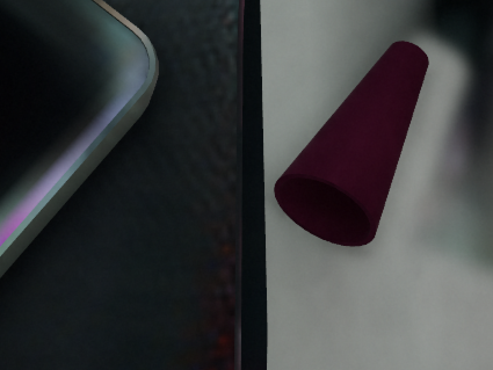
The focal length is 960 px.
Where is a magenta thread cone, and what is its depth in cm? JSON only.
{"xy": [353, 187], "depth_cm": 40.9}
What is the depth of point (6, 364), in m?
0.17
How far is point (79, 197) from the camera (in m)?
0.18
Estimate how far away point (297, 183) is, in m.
0.45
